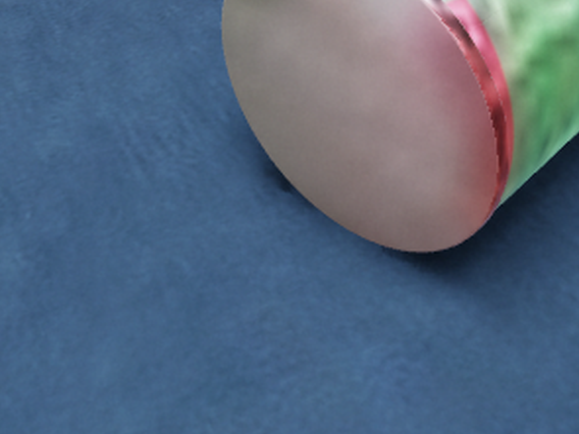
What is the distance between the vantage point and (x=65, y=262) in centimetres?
17.2

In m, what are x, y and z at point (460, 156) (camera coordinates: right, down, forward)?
(0.028, -0.010, 0.134)

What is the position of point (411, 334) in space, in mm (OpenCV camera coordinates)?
(23, 23, 153)

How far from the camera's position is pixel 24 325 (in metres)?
0.161

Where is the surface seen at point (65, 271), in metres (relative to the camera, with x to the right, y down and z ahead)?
(-0.051, 0.012, 0.170)

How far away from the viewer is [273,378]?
148mm

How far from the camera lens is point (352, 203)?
0.166 metres

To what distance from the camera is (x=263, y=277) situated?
16.5 cm

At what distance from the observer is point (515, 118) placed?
0.423 feet

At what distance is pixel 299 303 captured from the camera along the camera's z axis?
160 millimetres

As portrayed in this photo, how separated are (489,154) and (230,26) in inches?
2.41

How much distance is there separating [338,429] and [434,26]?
7.1 centimetres

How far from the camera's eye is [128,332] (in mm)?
157

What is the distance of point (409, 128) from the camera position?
0.139 m

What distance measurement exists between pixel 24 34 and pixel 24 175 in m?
0.073
